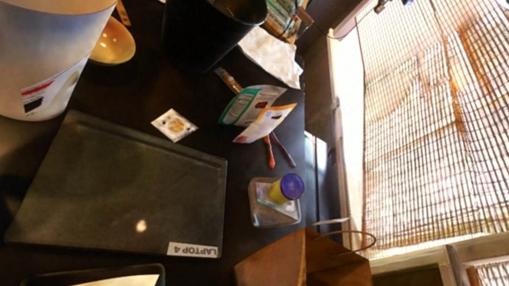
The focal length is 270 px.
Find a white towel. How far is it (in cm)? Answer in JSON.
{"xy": [276, 53], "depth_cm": 120.8}
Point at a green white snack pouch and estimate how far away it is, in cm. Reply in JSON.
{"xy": [256, 100], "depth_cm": 83.7}
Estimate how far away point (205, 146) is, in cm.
81.5
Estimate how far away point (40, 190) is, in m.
0.515
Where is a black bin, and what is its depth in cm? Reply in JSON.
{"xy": [184, 20], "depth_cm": 71.3}
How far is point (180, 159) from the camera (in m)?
0.719
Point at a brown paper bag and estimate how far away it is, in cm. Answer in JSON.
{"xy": [339, 275], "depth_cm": 71.3}
